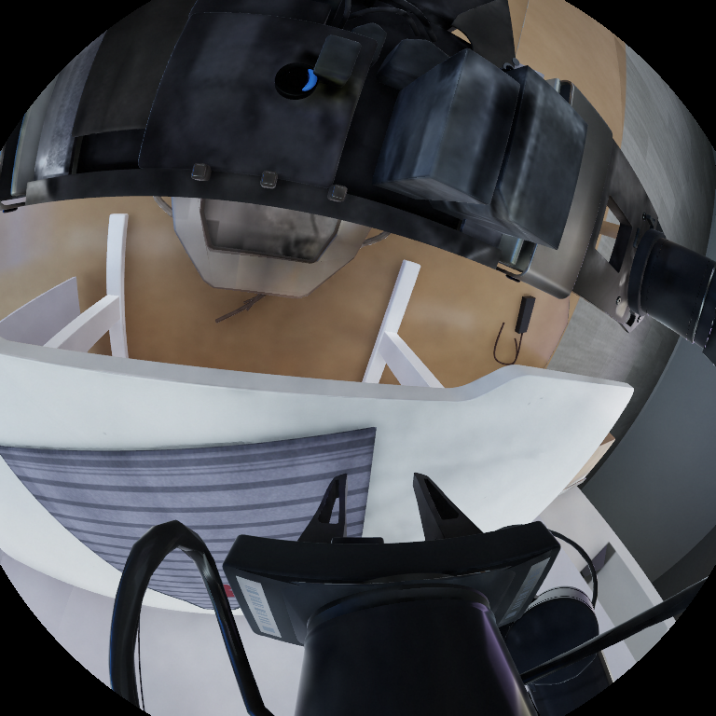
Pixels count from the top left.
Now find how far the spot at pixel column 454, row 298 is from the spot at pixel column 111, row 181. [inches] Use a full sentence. The segment joining the spot at pixel column 111, row 181 and the spot at pixel column 454, row 298 has a length of 42.6 inches.
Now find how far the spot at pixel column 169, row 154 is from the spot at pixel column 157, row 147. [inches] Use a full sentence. The segment joining the spot at pixel column 157, row 147 and the spot at pixel column 169, row 154 has a length of 0.3 inches.
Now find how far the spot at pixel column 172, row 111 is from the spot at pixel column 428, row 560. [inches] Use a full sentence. The segment joining the spot at pixel column 428, row 560 and the spot at pixel column 172, row 111 has a length of 7.2 inches.
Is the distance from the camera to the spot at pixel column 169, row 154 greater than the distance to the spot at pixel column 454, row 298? no
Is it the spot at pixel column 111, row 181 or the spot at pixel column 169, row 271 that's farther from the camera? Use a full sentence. Between the spot at pixel column 111, row 181 and the spot at pixel column 169, row 271, the more distant from the lens is the spot at pixel column 169, row 271.
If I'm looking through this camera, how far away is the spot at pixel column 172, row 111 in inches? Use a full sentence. Relative to the camera, the spot at pixel column 172, row 111 sits at a depth of 2.5 inches.
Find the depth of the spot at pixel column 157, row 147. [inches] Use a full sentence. Measured from the camera, the spot at pixel column 157, row 147 is 2.8 inches away.
